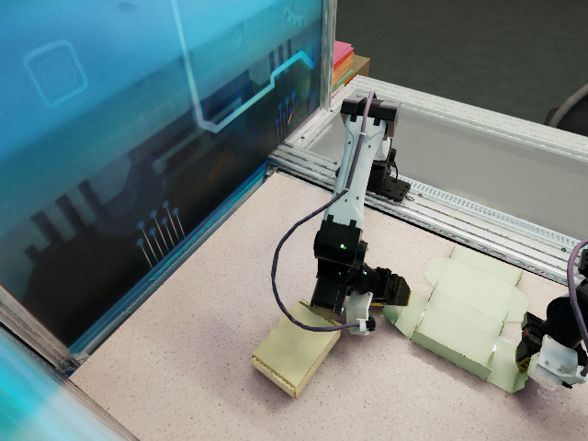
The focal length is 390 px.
Farther one, the green cardboard box located at (459, 339) or pixel (36, 211)?
A) pixel (36, 211)
B) the green cardboard box located at (459, 339)
Answer: B
Farther one, the yellow cardboard box located at (288, 370) or pixel (153, 267)?
A) the yellow cardboard box located at (288, 370)
B) pixel (153, 267)
Answer: B
Farther one, pixel (250, 248) or pixel (171, 148)?
A) pixel (250, 248)
B) pixel (171, 148)
Answer: A
Farther one, pixel (353, 66) or pixel (23, 326)?
A) pixel (353, 66)
B) pixel (23, 326)
Answer: A
Give the depth of pixel (584, 88) relative to the camera.
A) 132.0 cm
B) 74.2 cm
C) 234.7 cm
Answer: A
How far is it from the yellow cardboard box located at (288, 370) over to the green cardboard box located at (459, 339)?
A) 34.7 cm
B) 55.8 cm
C) 89.6 cm
Answer: A
how far is pixel (250, 248) from pixel (584, 88) in real life
A) 180.5 cm
B) 126.9 cm
Answer: B
Next, the distance between pixel (36, 211) and pixel (153, 267).
A) 33.7 cm
B) 68.4 cm
Answer: A
